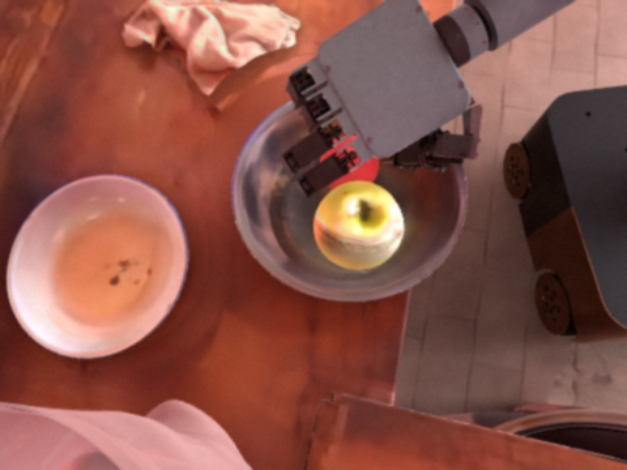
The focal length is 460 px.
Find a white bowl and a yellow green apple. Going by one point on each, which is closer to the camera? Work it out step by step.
White bowl: pixel (112, 286), depth: about 50.9 cm
Yellow green apple: pixel (354, 235), depth: about 41.7 cm
Depths: 41.7 < 50.9
Closer: yellow green apple
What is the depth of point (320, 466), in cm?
38.3
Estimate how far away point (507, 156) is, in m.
1.20
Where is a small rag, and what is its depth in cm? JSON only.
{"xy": [200, 43], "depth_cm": 56.5}
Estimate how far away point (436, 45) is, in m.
0.36
